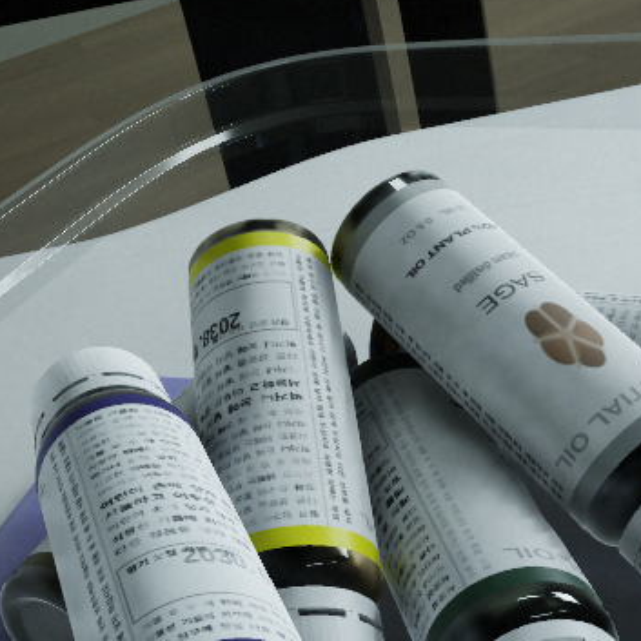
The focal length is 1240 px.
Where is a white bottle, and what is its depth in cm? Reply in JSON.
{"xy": [171, 571], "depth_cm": 13.2}
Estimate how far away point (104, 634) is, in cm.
13.1
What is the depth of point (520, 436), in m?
0.173
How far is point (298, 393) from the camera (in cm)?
17.5
